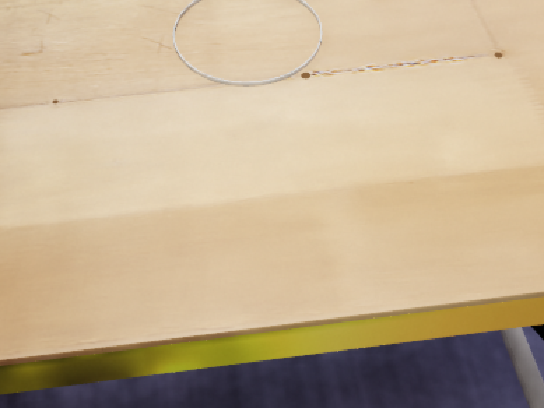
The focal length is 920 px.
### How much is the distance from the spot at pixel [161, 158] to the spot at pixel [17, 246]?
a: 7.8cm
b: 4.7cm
a

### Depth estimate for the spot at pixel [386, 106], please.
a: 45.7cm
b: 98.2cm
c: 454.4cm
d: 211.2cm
a

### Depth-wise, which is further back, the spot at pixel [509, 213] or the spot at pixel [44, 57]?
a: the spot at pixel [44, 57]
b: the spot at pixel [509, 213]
a

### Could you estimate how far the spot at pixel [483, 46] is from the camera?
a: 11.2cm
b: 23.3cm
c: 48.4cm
c

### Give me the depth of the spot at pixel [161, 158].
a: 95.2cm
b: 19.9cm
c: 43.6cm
c

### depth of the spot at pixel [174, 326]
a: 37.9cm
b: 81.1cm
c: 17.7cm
a

